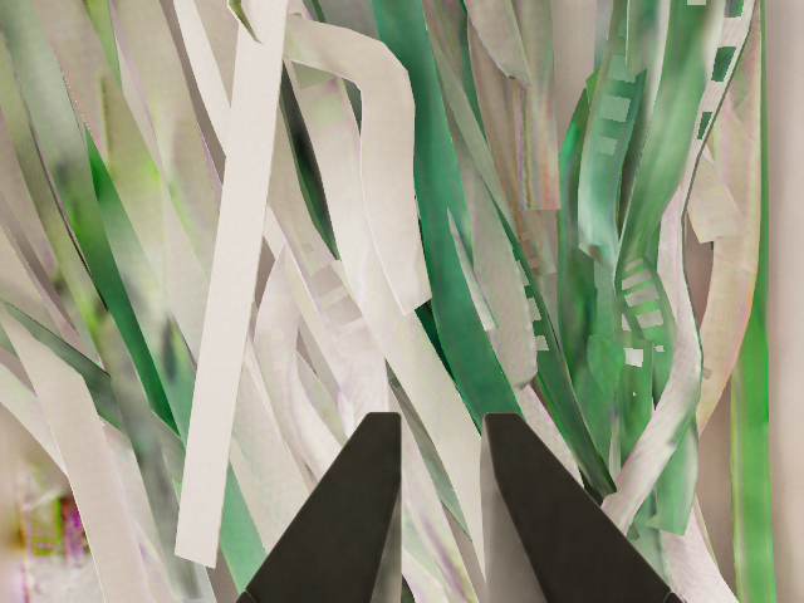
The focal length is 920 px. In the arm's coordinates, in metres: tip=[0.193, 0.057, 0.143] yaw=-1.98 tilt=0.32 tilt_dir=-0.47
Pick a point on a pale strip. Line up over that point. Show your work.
Pale strip: at (686, 391)
Where the gripper would land: (417, 294)
Error right in the image ~ 0.057 m
Error up in the image ~ -0.022 m
Image right, in the arm's axes = (cos(yaw), sin(yaw)) = (cos(-1.98), sin(-1.98)) = (-0.398, -0.917)
Image up, in the arm's axes = (-sin(yaw), cos(yaw)) = (0.917, -0.398)
Move = error right * image right + error up * image up = 0.057 * (-0.398, -0.917) + (-0.022) * (0.917, -0.398) = (-0.043, -0.044) m
New position = tip + move = (0.193, 0.057) + (-0.043, -0.044) = (0.150, 0.013) m
Distance to move = sqrt((-0.043)**2 + (-0.044)**2) = 0.062 m
Lined up before moving (within 0.02 m)? 0.062 >= 0.02, so no
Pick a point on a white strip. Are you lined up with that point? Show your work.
White strip: at (225, 352)
Where the gripper would land: (417, 294)
Error right in the image ~ -0.038 m
Error up in the image ~ -0.006 m
Image right, in the arm's axes = (cos(yaw), sin(yaw)) = (cos(-1.98), sin(-1.98)) = (-0.398, -0.917)
Image up, in the arm's axes = (-sin(yaw), cos(yaw)) = (0.917, -0.398)
Move = error right * image right + error up * image up = -0.038 * (-0.398, -0.917) + (-0.006) * (0.917, -0.398) = (0.010, 0.037) m
New position = tip + move = (0.193, 0.057) + (0.010, 0.037) = (0.203, 0.094) m
Distance to move = sqrt(0.010**2 + 0.037**2) = 0.038 m
Lined up (within 0.02 m)? 0.038 >= 0.02, so no
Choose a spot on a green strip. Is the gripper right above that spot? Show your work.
Green strip: at (647, 304)
Where the gripper would land: (417, 294)
Error right in the image ~ 0.050 m
Error up in the image ~ -0.005 m
Image right, in the arm's axes = (cos(yaw), sin(yaw)) = (cos(-1.98), sin(-1.98)) = (-0.398, -0.917)
Image up, in the arm's axes = (-sin(yaw), cos(yaw)) = (0.917, -0.398)
Move = error right * image right + error up * image up = 0.050 * (-0.398, -0.917) + (-0.005) * (0.917, -0.398) = (-0.024, -0.044) m
New position = tip + move = (0.193, 0.057) + (-0.024, -0.044) = (0.169, 0.013) m
Distance to move = sqrt((-0.024)**2 + (-0.044)**2) = 0.050 m
Lined up (within 0.02 m)? 0.050 >= 0.02, so no
